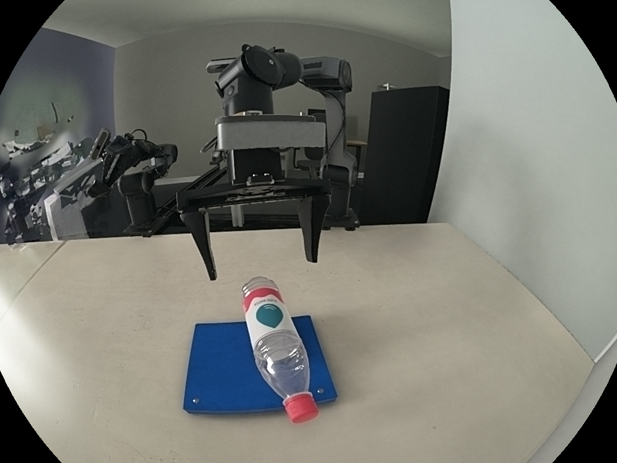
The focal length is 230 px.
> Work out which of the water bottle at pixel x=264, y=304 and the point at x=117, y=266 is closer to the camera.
water bottle at pixel x=264, y=304
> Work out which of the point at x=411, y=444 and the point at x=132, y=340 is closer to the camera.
point at x=411, y=444
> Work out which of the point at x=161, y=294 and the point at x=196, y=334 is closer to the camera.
point at x=196, y=334
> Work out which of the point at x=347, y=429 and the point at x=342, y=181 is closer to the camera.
point at x=347, y=429
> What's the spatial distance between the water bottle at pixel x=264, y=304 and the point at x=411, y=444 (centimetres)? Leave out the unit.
26.9
